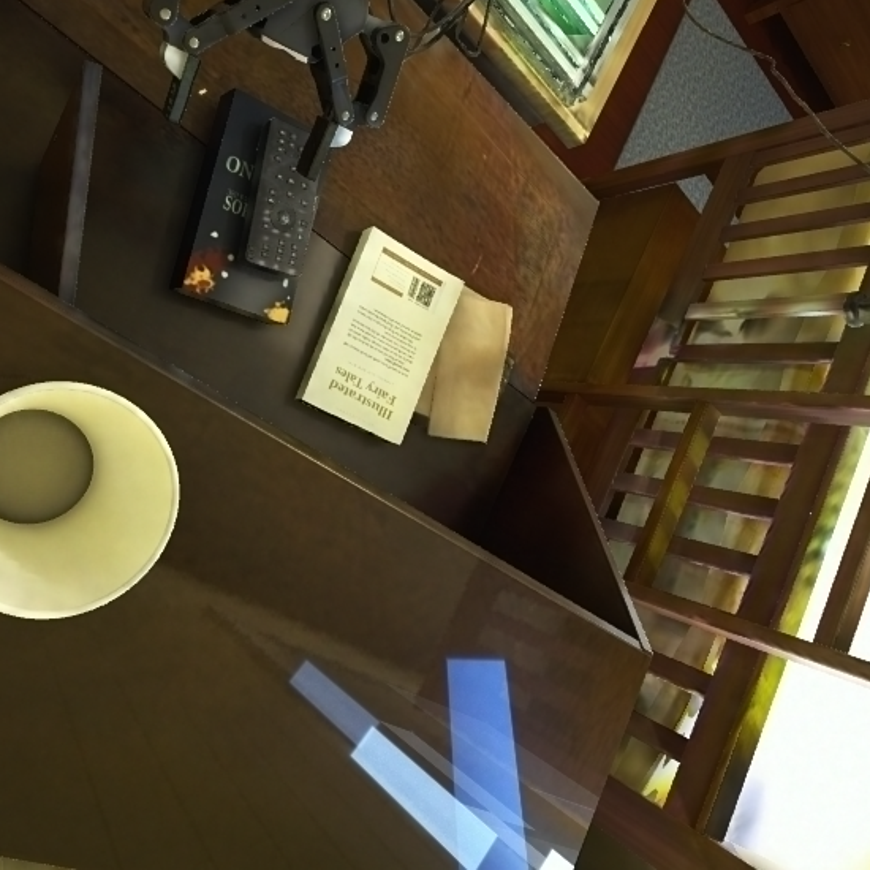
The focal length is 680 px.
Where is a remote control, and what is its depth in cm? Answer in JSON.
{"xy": [263, 234], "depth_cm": 62.0}
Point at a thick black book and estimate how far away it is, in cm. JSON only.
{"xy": [225, 203], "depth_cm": 62.5}
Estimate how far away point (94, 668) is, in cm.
37.6
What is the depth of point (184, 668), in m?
0.402
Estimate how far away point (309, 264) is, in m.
0.706
